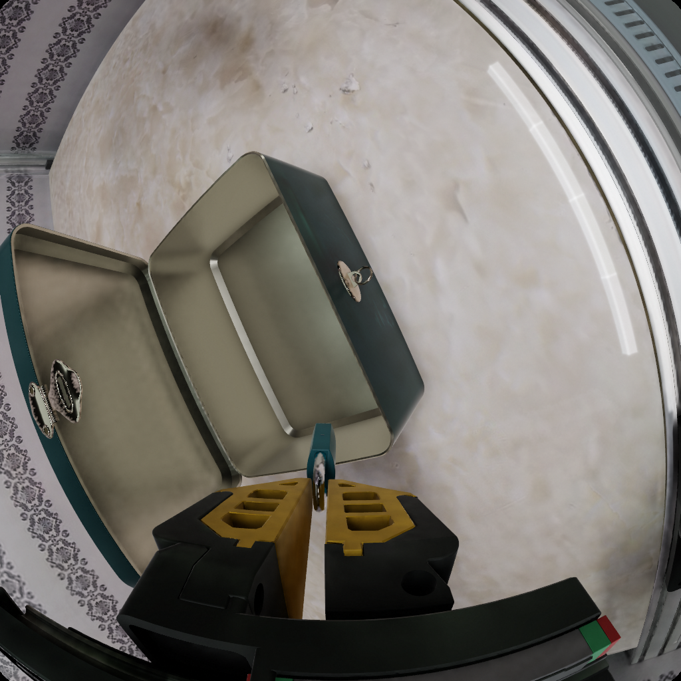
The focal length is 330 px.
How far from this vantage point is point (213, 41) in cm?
21.2

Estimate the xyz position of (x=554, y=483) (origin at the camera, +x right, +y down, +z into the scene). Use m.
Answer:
(0.147, 0.098, 0.177)

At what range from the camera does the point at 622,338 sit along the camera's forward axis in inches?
5.59

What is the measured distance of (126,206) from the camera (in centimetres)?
31.4

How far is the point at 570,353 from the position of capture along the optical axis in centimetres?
16.0

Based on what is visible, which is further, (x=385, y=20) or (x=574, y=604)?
(x=385, y=20)

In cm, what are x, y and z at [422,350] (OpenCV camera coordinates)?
(5.2, 0.6, 20.1)

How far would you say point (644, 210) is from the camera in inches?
4.68

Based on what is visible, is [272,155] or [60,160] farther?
[60,160]

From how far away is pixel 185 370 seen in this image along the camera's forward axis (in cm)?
21.4

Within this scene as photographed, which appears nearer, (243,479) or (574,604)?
(574,604)

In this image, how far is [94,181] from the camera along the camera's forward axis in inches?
13.73

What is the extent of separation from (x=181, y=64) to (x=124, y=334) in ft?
0.998

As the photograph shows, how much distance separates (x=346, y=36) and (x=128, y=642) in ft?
2.894

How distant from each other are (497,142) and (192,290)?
9.20 inches

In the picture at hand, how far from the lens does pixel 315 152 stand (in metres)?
0.201

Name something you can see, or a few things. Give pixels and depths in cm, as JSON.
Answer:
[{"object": "padlock", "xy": [320, 448], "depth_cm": 12.0}, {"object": "tin box", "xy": [302, 304], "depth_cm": 23.0}]

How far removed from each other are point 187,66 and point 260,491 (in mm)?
388
